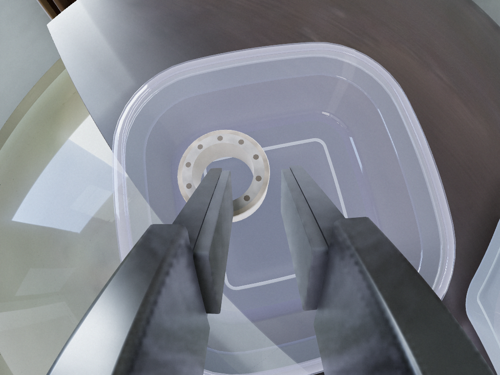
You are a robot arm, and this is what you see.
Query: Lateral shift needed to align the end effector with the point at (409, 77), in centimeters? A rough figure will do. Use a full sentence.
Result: The sideways correction needed to align the end effector with the point at (409, 77) is 12cm right.
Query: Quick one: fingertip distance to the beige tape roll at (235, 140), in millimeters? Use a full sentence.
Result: The distance separating the beige tape roll at (235, 140) from the fingertips is 30mm.
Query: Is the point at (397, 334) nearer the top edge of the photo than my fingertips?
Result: No.
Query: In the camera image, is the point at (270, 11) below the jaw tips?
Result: No.
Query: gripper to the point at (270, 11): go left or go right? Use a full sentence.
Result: To line up with the point at (270, 11), the gripper must shift right.
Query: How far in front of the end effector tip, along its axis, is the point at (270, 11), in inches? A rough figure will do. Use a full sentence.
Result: Looking down the gripper's axis, the fingertips are behind the point at (270, 11) by 5in.
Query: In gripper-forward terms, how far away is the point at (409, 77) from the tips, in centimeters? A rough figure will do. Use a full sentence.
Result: Projected onto the approach axis, the distance from the fingertips to the point at (409, 77) comes to 8cm.
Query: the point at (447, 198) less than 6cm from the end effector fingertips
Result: no
